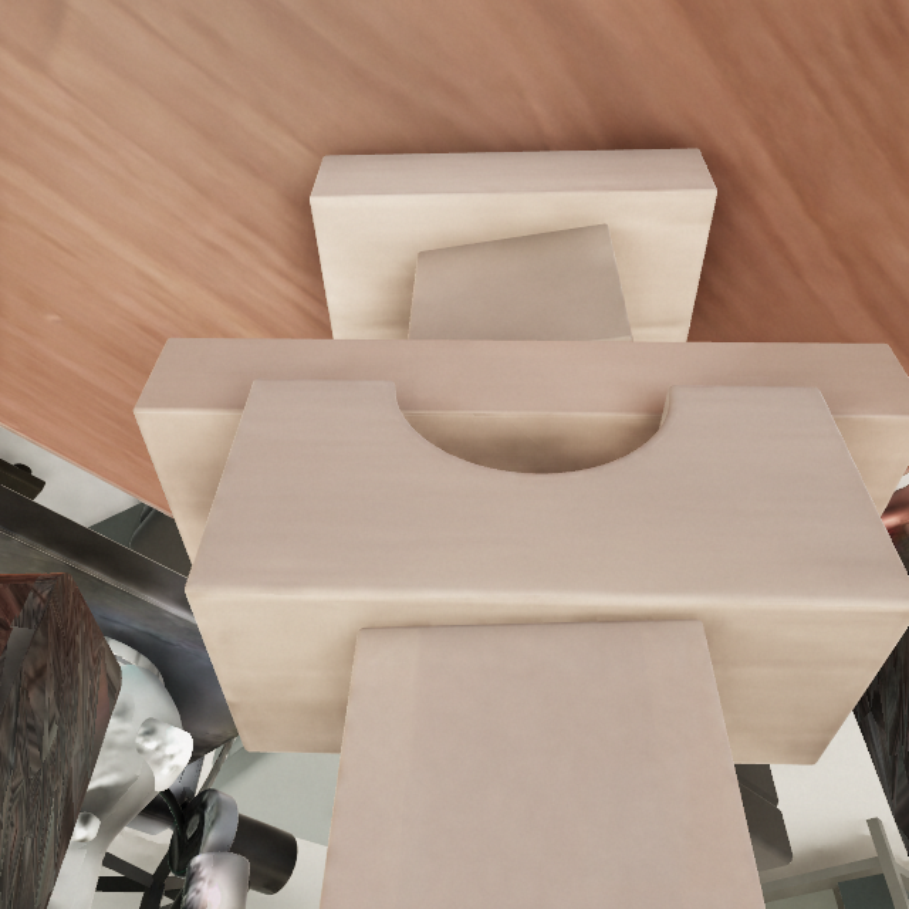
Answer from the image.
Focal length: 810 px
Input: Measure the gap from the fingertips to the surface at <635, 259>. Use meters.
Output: 0.054 m
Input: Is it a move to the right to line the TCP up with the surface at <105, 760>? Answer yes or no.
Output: no
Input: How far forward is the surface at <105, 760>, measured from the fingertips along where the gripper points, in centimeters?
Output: 6.5 cm
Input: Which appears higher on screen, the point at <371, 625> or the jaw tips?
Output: the jaw tips
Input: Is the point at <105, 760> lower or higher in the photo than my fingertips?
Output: lower
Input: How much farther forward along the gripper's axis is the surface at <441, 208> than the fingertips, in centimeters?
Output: 4.8 cm
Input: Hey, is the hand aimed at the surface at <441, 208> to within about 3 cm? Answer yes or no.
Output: yes
